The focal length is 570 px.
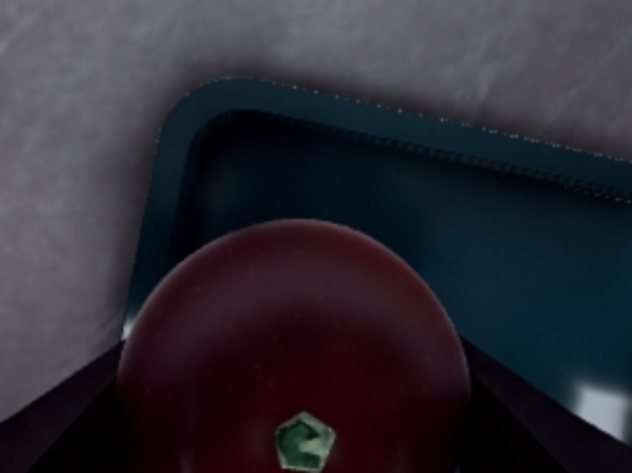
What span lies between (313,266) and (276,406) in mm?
22

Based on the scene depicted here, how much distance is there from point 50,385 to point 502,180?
0.14 meters

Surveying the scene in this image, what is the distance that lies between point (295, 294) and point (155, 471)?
0.110 feet

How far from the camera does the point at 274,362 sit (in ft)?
0.29

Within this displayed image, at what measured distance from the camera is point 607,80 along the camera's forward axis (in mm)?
164

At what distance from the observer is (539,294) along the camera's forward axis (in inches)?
6.77

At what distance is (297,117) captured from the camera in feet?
0.49

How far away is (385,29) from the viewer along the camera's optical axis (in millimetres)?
158

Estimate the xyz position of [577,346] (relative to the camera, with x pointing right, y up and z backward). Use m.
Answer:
(0.079, -0.032, -0.176)

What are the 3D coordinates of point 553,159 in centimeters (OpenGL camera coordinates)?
(6.6, 2.2, -15.6)

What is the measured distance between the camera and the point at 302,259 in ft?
0.30

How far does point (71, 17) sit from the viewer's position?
0.15 metres

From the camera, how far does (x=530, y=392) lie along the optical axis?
98 mm

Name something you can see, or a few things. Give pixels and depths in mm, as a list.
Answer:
- dark purple fruit (327, 460): 93 mm
